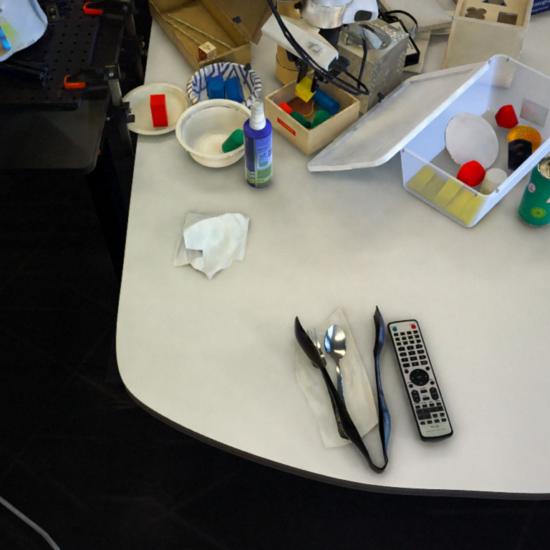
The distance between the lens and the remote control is 1.14 m.
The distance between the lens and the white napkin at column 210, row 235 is 1.36 m.
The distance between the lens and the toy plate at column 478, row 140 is 1.44 m.
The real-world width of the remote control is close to 0.05 m.
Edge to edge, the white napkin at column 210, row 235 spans 0.12 m.
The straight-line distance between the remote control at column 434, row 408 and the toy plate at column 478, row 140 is 0.56 m.
